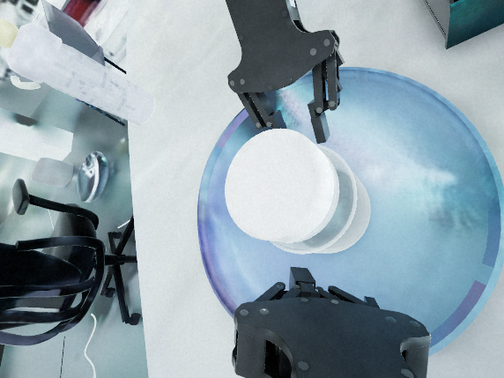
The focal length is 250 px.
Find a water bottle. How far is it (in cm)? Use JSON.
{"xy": [78, 72], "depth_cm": 36.9}
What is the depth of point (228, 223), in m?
0.284
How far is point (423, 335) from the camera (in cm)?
10.7
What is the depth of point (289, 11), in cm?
16.8
